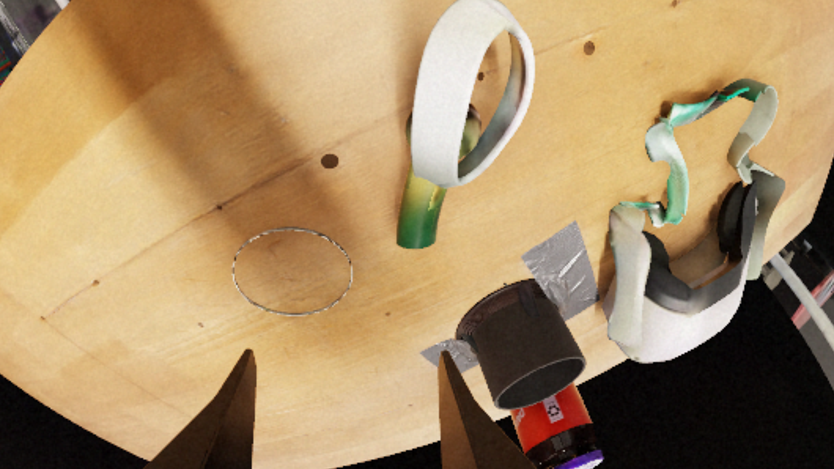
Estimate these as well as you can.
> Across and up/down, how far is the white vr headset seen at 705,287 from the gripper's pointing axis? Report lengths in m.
You'd move 0.283 meters right and 0.025 meters down.
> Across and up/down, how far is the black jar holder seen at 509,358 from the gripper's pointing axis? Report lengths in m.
Shift 0.112 meters right and 0.080 meters down.
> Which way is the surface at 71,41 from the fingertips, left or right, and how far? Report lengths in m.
My estimate is 0.140 meters left.
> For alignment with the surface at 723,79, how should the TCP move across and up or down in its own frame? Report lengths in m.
Shift 0.277 meters right and 0.136 meters up.
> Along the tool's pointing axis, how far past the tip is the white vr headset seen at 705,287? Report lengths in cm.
7.1 centimeters ahead.
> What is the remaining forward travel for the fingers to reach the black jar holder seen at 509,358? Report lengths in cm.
8.3 centimeters in the pointing direction.
